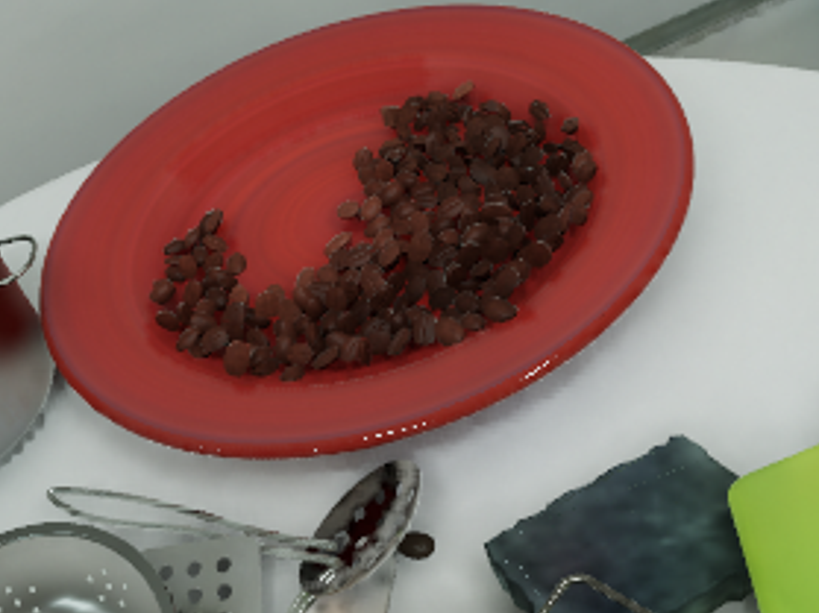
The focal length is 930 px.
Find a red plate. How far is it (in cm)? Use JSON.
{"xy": [292, 151], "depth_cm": 40.3}
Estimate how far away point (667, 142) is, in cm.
32.5
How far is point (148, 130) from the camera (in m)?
0.404
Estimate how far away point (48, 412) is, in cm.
32.0
